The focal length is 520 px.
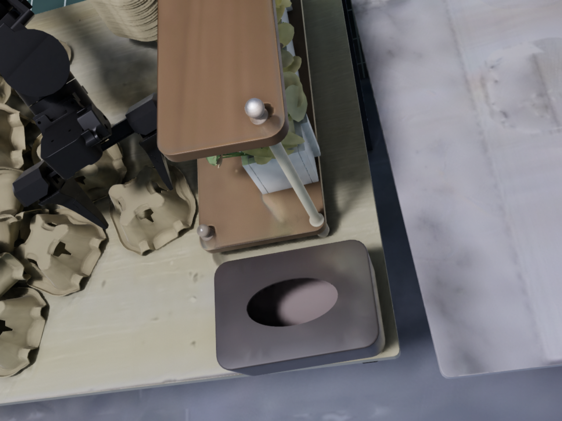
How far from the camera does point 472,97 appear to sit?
61.7 cm

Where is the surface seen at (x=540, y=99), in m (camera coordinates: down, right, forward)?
(-0.126, 0.294, 0.595)

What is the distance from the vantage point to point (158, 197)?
2.025 ft

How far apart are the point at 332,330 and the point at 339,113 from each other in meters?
0.29

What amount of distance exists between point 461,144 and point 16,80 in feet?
1.50

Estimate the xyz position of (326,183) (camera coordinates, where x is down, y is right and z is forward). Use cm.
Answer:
(-3.1, 5.4, 62.2)

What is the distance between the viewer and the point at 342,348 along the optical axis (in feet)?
1.57

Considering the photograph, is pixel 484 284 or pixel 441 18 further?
pixel 441 18

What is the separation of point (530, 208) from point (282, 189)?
265 millimetres

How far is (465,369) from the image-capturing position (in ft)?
1.69

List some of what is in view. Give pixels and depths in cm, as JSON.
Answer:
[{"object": "beige pulp cup carrier", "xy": [134, 232], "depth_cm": 62.5}, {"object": "brown wooden flower shelf", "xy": [241, 104], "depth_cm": 39.5}, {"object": "dark brown box", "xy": [254, 307], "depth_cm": 58.6}]

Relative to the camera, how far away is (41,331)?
25.31 inches

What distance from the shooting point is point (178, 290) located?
620 millimetres

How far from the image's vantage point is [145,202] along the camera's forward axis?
61.9 cm

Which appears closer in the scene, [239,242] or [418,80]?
[239,242]

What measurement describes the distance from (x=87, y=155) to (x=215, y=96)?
17.5 cm

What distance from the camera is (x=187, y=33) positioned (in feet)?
1.42

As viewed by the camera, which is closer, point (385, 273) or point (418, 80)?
point (385, 273)
